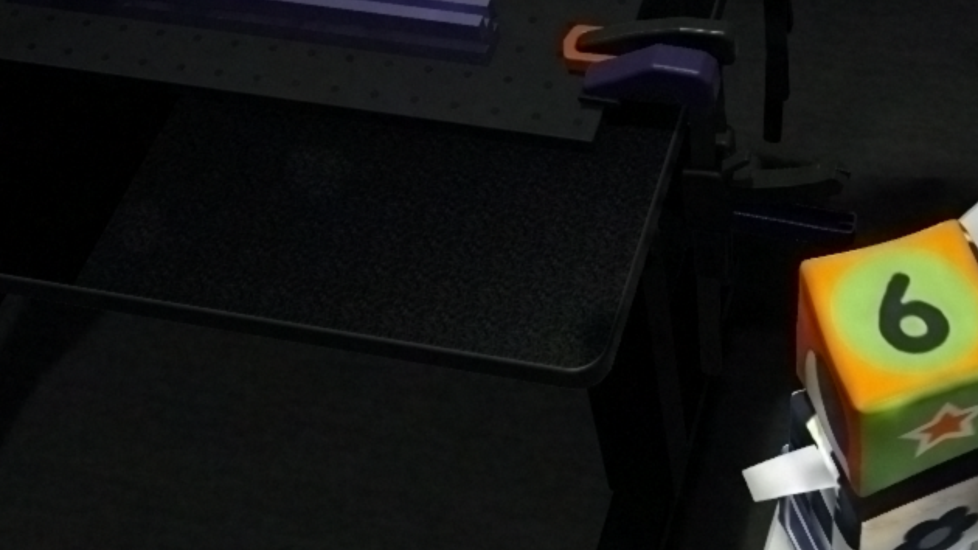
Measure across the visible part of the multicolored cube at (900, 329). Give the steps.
Actual size: about 10.1 cm
Edge pixels: (865, 247), (955, 456)
Size in pixels = sqrt((955 - 865)^2 + (456 - 247)^2) = 228 px
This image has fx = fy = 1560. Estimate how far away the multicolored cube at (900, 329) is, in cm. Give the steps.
Distance from the camera = focal length * actual size / size in pixels = 1560 * 10.1 / 228 = 69.1 cm
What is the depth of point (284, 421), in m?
1.79
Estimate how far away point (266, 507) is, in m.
1.72
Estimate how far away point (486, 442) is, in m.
1.76
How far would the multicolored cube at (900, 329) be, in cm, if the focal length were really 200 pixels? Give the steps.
Distance from the camera = focal length * actual size / size in pixels = 200 * 10.1 / 228 = 8.9 cm
